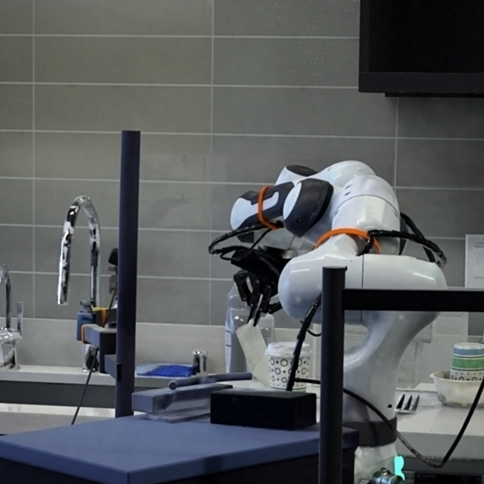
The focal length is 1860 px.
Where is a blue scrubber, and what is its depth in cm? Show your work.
Position in the image: (182, 369)
Edges: (136, 369), (192, 371)
Apparent span = √((192 − 136)² + (371 − 369)²) = 56 px
Physical span ≈ 11.8 cm
Distance from the camera = focal length × physical span ÷ apparent span = 1860 × 11.8 ÷ 56 = 391.9 cm
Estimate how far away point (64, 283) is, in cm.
378.3
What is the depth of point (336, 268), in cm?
232.8
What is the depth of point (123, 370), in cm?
283.9
